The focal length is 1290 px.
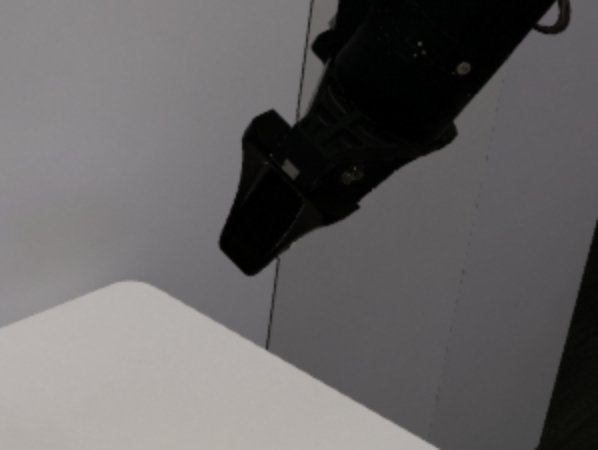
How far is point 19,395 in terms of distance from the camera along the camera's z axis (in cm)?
104.5

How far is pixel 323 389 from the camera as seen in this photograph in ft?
3.629

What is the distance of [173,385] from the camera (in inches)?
42.69

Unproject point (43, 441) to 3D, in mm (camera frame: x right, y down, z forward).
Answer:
(-198, 167, 994)

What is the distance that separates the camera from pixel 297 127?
503 mm

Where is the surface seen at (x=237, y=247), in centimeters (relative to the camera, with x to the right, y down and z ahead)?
(-2.7, 1.0, 57.2)

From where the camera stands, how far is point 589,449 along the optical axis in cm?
238.1

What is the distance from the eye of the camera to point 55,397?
3.440 feet

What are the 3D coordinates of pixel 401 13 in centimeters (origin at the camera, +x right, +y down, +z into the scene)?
(4.1, -8.4, 51.6)

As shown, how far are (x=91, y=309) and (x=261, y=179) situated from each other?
0.661 meters

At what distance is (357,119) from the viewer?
0.532 metres

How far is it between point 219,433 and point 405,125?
21.59 inches

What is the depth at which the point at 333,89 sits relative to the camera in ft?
1.778

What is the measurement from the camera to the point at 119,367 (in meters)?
1.099

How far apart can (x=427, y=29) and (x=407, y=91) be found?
0.093 feet
